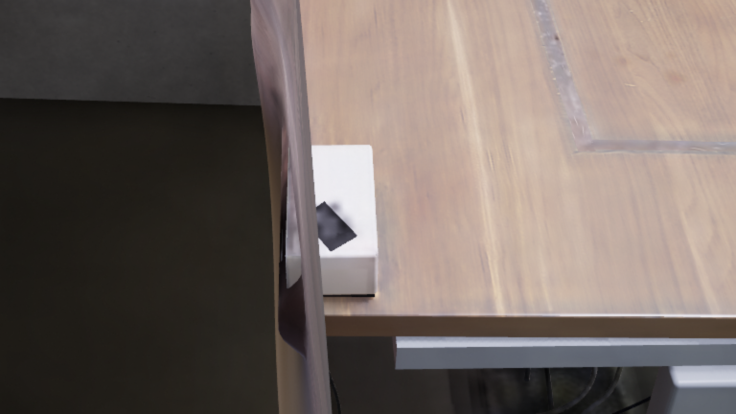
Which is the closer of the two, the spot at pixel (42, 351) or the spot at pixel (398, 287)?
=> the spot at pixel (398, 287)
Which is the closer of the two, the spot at pixel (404, 373) or the spot at pixel (553, 319)?
=> the spot at pixel (553, 319)
Which is the closer of the two, the spot at pixel (195, 314) or the spot at pixel (42, 20)?
=> the spot at pixel (195, 314)
Let me check the distance from the spot at pixel (404, 373) to the spot at pixel (604, 373). In m, please.
=> ~0.34m
Need depth of the spot at pixel (604, 373) from the camera. In m, please.
=> ~2.09m
